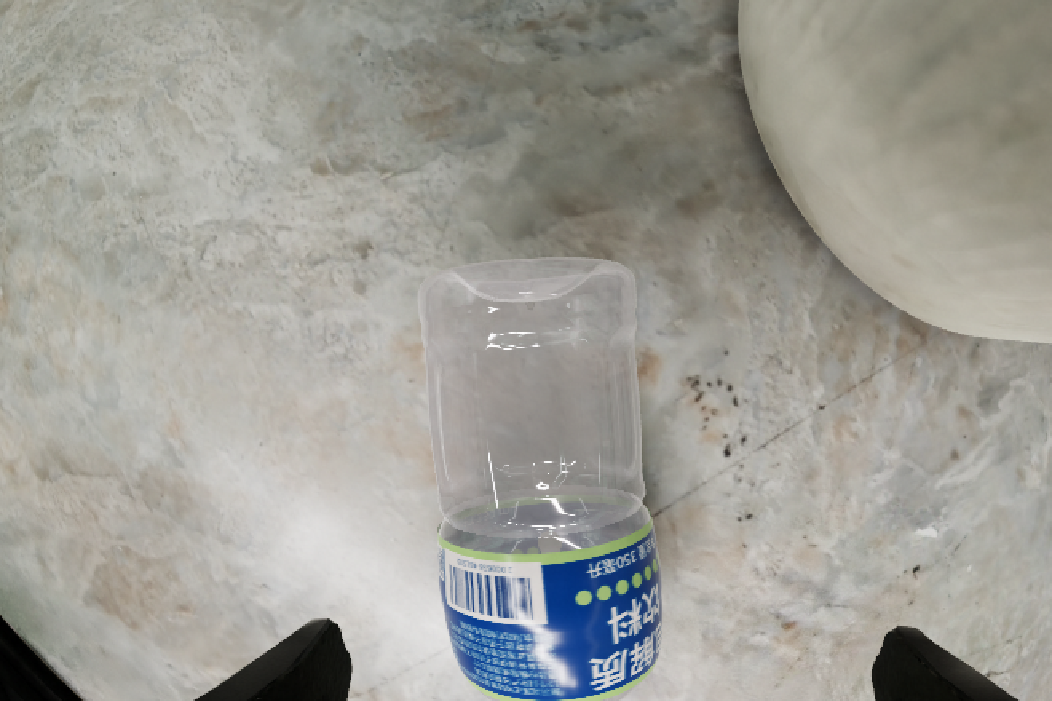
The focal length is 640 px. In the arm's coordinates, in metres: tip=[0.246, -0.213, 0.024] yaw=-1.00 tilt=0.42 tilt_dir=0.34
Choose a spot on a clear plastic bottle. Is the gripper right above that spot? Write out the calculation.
Clear plastic bottle: at (541, 569)
Spot straight below the gripper: (588, 551)
Gap right in the picture ≈ -0.011 m
Gap up in the picture ≈ -0.004 m
Picture right, in the arm's axes = (cos(yaw), sin(yaw)) = (cos(-1.00), sin(-1.00)) = (0.540, -0.841)
Picture up, in the arm's axes = (-sin(yaw), cos(yaw)) = (0.841, 0.540)
Move = gap right × picture right + gap up × picture up = -0.011 × (0.540, -0.841) + (-0.004) × (0.841, 0.540) = (-0.009, 0.007) m
Target = tip + move = (0.246, -0.213) + (-0.009, 0.007) = (0.237, -0.206) m
Length of the move = √((-0.009)² + 0.007²) = 0.011 m
Lined up (within 0.02 m)? 0.011 < 0.02, so yes
